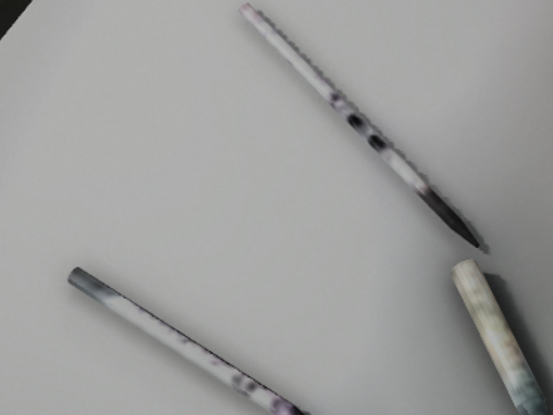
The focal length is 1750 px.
Can you tell how far the marker at column 470, row 272 is from the camera? (in millimeters) Use a full sentence. Along the camera's viewing axis, the marker at column 470, row 272 is 707 mm out.
What depth does the camera see the spot at column 523, row 229 at? (in millimeters) Use a full sentence. The image puts the spot at column 523, row 229 at a depth of 729 mm.
How far is the pen at column 178, row 345 from me, looking through this camera? (in millimeters) Use a full sentence. In this image, the depth of the pen at column 178, row 345 is roughly 703 mm.
I'd like the distance from the camera to the spot at column 447, row 105. (in millimeters) Use a full sentence. The camera depth at the spot at column 447, row 105 is 757 mm.
The spot at column 279, row 391 is how far from the camera? (in millimeters) Use a full sentence. From the lens, the spot at column 279, row 391 is about 701 mm away.
What distance is the spot at column 130, row 302 from the camera at? (in millimeters) Use a full sentence. Looking through the camera, the spot at column 130, row 302 is about 712 mm away.
What's the camera depth reading for the spot at column 297, row 382? (in millimeters) Use a full sentence. The camera is separated from the spot at column 297, row 382 by 702 mm.
What's the z-distance of the spot at column 137, row 158 from the camera? (in millimeters) Use a full sentence. The spot at column 137, row 158 appears at a camera distance of 750 mm.
